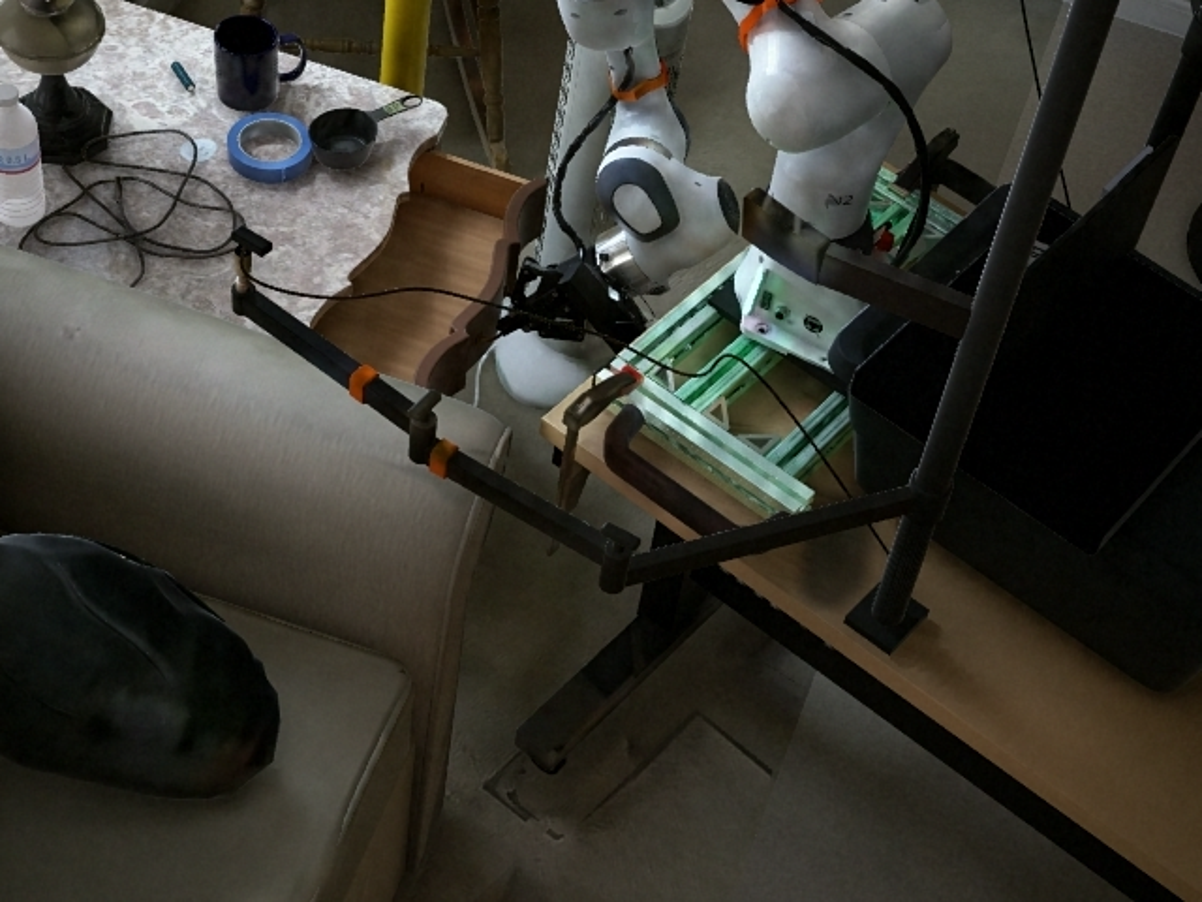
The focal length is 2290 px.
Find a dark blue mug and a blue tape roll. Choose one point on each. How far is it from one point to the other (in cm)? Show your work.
Dark blue mug: pixel (243, 61), depth ~ 291.6 cm
Blue tape roll: pixel (271, 126), depth ~ 295.2 cm
Difference in the image plane ~ 8.5 cm
Depth difference = 295.2 - 291.6 = 3.6 cm
Straight-line distance = sqrt(difference in the image plane**2 + depth difference**2) = sqrt(8.5**2 + 3.6**2) = 9.2 cm
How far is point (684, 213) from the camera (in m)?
2.712
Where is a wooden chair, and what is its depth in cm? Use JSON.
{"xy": [491, 123], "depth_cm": 365.9}
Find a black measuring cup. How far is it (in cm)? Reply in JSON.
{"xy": [344, 130], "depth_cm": 297.1}
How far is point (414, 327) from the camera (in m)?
2.917
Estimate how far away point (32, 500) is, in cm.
260.2
